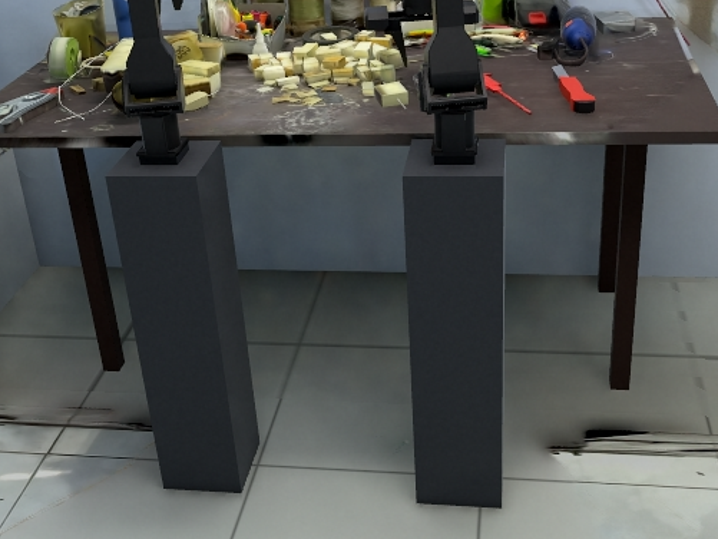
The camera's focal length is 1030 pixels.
measured depth of the cordless drill seen at (545, 3): 7 feet
the surface at (449, 129) z distance from camera: 5 feet
the cream block seen at (396, 92) depth: 6 feet
